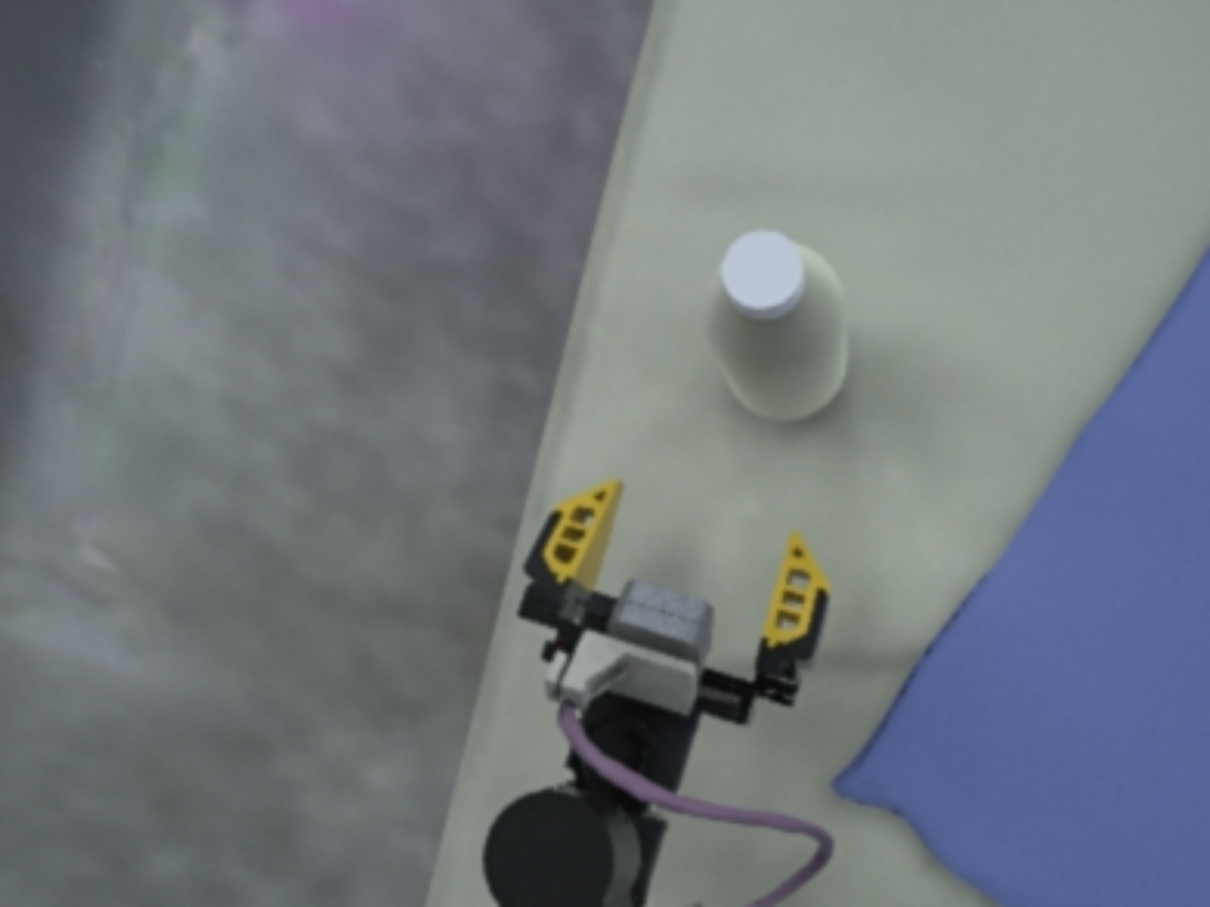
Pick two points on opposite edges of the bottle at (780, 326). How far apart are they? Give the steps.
Physical span ≈ 6.6 cm
Edges: (702, 326), (844, 326)
Apparent span = 844 - 702 = 142 px
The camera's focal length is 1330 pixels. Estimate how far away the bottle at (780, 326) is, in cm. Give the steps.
Distance = focal length × physical span / apparent span = 1330 × 6.6 / 142 = 61.8 cm
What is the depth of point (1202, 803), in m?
0.69
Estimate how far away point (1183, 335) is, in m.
0.71
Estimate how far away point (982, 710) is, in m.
0.71
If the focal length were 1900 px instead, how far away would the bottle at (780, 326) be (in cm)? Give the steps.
Distance = focal length × physical span / apparent span = 1900 × 6.6 / 142 = 88.3 cm
